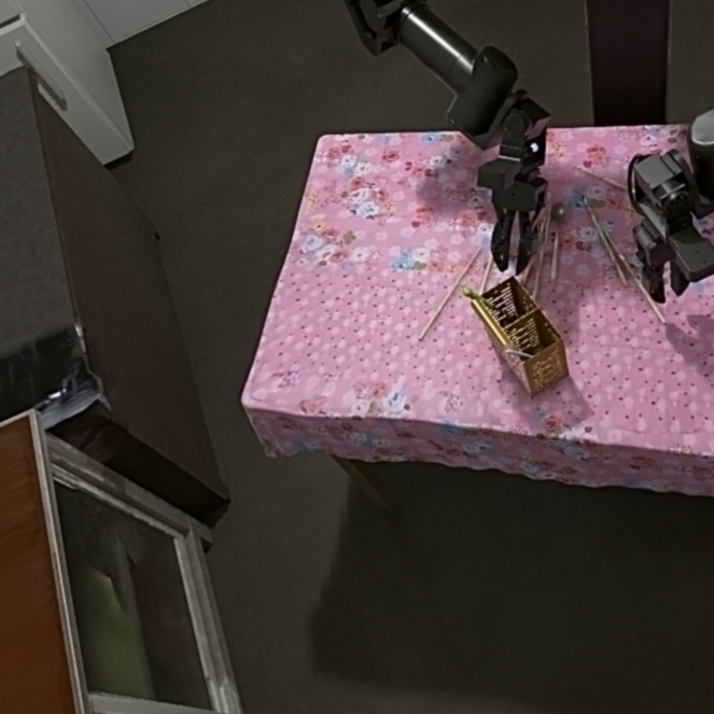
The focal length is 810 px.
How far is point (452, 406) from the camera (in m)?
1.429
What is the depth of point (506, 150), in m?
1.298
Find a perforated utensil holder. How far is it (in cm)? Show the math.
Position in the image: (503, 338)
Endpoints: (490, 288), (557, 381)
Apparent size = √((557 − 490)² + (381 − 288)²) = 115 px
Actual size ≈ 19.6 cm
Distance from the camera = focal length × actual size ÷ apparent size = 810 × 19.6 ÷ 115 = 138.1 cm
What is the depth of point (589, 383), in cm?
139.2
